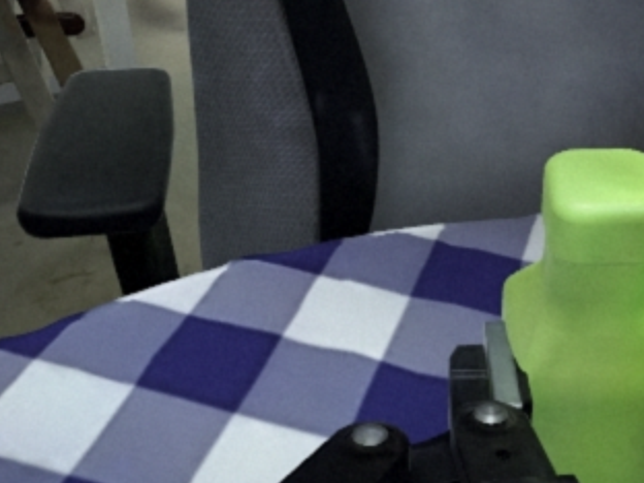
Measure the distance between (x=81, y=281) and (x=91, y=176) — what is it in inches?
38.76

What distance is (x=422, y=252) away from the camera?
37.4cm

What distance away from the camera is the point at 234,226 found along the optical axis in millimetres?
459

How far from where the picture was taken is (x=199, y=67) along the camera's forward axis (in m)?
0.390

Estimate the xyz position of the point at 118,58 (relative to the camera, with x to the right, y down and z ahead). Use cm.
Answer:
(-49.3, -45.9, 200.7)

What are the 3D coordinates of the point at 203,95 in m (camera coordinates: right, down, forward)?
(-0.058, -0.075, 0.404)

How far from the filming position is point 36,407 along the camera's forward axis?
31.8cm

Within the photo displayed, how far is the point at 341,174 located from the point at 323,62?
63 millimetres

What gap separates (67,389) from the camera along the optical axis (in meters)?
0.324

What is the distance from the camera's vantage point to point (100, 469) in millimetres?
295

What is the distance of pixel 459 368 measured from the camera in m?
0.146

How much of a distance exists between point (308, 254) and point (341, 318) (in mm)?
46

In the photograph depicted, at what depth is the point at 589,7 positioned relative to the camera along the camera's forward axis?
352 mm

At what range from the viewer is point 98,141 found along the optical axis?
611 millimetres

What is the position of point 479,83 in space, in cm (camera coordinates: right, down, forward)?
(8.1, -8.1, 38.4)
